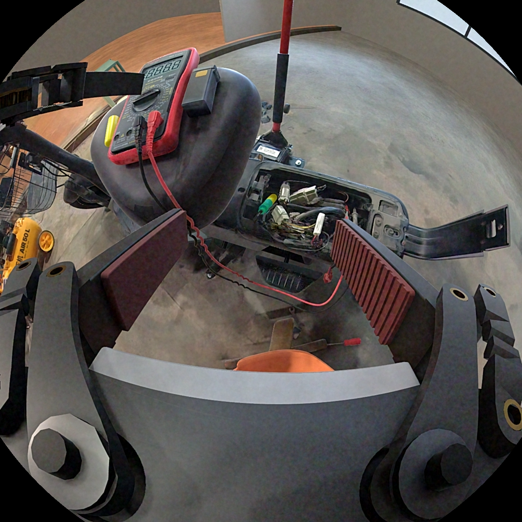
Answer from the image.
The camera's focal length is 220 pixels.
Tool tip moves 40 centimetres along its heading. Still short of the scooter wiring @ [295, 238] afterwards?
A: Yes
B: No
B

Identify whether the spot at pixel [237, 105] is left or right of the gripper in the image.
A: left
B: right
A

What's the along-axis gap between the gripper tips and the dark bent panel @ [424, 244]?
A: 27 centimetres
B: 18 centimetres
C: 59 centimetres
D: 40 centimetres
B

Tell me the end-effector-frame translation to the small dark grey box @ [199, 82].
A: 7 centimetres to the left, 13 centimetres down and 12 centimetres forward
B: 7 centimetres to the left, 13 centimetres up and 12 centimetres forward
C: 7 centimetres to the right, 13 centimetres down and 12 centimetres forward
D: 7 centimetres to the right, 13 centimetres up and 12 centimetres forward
B

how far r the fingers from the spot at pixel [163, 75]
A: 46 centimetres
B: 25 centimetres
B

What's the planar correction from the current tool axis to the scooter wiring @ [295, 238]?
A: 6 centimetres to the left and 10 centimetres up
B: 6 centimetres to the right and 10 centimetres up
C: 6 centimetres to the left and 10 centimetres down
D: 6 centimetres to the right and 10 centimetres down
D

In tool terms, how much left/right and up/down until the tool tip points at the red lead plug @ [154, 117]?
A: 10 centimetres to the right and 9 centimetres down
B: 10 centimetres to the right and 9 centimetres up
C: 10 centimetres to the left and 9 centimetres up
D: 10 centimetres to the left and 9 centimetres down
C

